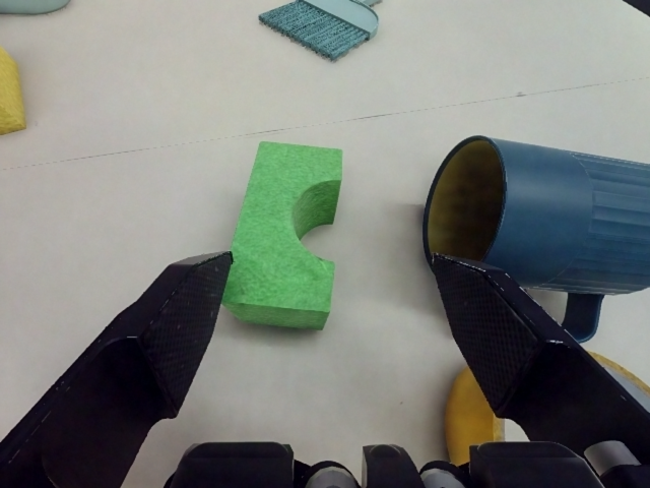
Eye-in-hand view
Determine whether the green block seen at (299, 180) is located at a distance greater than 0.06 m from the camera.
yep

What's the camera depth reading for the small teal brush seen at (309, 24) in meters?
0.309

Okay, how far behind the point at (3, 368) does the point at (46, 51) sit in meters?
0.127

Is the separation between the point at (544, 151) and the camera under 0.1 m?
nope

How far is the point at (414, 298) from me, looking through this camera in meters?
0.169

